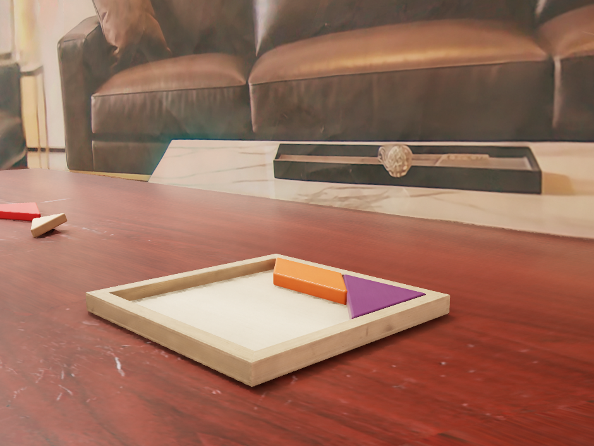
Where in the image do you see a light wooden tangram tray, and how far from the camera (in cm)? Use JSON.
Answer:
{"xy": [296, 333], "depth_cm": 36.3}

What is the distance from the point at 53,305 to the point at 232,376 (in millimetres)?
173

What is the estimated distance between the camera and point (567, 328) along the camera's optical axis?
0.385 m

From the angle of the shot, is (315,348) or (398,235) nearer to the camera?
(315,348)

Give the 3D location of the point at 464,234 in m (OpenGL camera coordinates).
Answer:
(0.168, -0.011, -0.668)

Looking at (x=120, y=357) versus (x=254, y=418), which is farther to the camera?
(x=120, y=357)

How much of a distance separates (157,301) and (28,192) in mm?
653

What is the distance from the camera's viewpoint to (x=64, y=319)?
40.0cm

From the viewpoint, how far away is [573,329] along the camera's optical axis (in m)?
0.383

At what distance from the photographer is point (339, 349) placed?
1.116 feet

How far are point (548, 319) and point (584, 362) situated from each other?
68mm

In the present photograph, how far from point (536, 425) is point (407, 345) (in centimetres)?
9.9

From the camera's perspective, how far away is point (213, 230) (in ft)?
2.248

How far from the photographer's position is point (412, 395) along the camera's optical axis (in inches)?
11.63

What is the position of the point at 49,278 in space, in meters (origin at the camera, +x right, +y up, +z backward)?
(-0.184, -0.041, -0.495)

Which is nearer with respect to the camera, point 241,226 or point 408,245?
point 408,245

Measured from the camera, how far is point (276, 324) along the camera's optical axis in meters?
0.377

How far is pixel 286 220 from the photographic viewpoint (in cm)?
74.7
